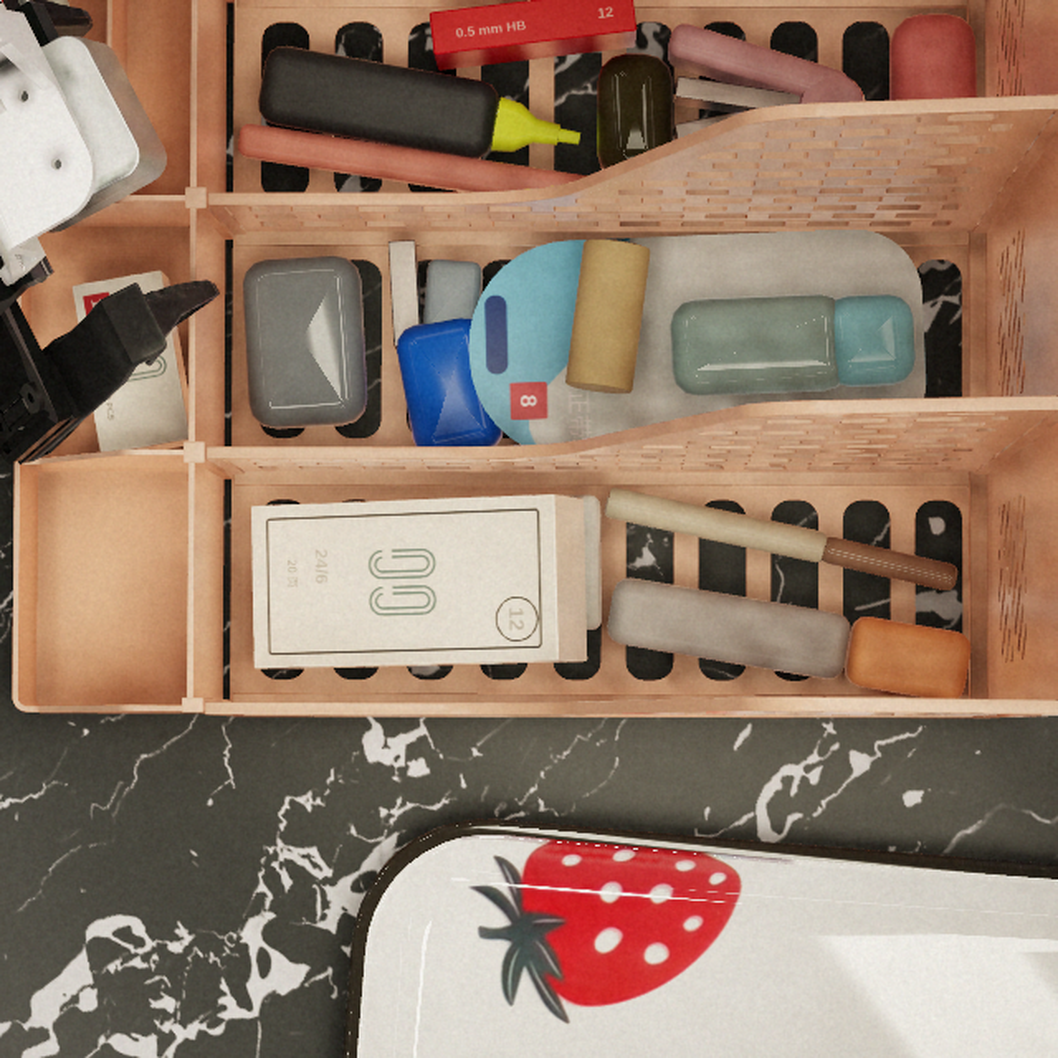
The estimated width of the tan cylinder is two centimetres.
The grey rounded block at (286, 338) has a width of four centimetres.
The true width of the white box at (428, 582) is five centimetres.
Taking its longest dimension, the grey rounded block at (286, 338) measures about six centimetres.
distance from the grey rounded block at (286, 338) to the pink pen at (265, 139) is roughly seven centimetres
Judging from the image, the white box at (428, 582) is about eleven centimetres long.
